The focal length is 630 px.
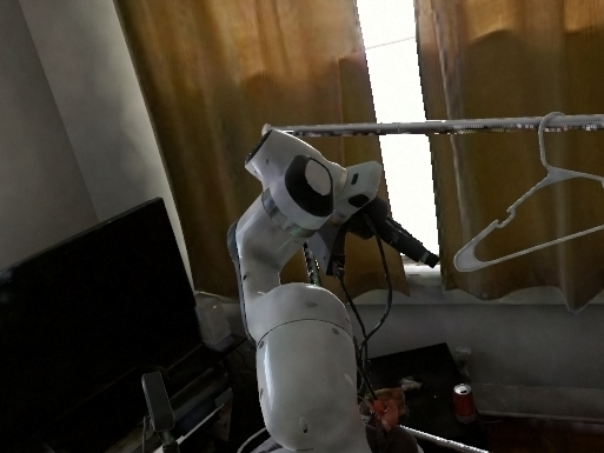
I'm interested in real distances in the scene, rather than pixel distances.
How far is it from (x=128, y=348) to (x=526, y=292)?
1.586 meters

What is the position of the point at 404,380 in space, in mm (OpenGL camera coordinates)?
(383, -576, -2349)

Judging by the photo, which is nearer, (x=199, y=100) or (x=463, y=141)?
(x=463, y=141)

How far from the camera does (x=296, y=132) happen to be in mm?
1358

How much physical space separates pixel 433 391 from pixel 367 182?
5.271ft

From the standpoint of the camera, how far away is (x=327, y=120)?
7.540ft

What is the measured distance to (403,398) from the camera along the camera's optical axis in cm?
230.7

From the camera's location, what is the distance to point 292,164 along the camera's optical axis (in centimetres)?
88.9

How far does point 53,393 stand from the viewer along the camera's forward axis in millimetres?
2349

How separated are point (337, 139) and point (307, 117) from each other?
0.479 feet

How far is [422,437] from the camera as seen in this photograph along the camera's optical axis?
152.0 centimetres

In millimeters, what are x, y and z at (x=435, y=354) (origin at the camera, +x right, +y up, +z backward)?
(538, -519, -2540)

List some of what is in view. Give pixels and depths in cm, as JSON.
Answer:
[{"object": "white hanger", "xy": [465, 259], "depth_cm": 107.8}]

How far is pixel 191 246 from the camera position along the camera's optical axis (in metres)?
2.849

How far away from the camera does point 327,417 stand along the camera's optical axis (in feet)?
2.009

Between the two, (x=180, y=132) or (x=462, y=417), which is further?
(x=180, y=132)

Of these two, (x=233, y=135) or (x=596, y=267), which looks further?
(x=233, y=135)

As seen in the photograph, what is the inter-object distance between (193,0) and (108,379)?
1.475m
